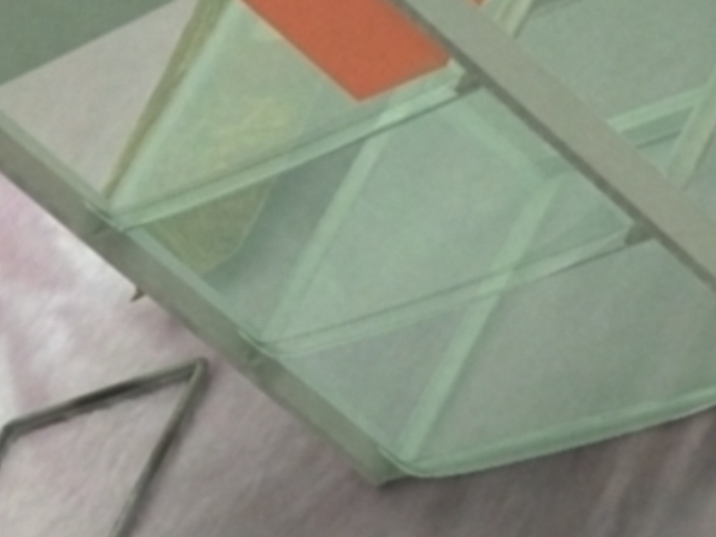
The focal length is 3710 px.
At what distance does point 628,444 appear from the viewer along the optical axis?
3.397 feet

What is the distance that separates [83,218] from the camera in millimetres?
1097

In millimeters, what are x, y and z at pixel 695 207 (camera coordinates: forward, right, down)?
(961, 86, -16)

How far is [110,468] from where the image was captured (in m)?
1.33

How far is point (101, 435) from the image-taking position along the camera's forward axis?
1358 mm

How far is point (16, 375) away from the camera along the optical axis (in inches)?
58.13

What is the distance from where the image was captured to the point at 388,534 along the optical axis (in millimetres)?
1115

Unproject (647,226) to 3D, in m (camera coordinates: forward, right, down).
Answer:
(0.954, 0.074, -0.011)

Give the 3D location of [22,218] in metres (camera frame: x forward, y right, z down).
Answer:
(1.611, -0.146, -0.022)

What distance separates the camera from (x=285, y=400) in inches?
44.30

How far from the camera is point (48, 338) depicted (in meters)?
1.48

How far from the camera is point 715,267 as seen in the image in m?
0.96

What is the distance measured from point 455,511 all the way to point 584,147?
0.593 feet
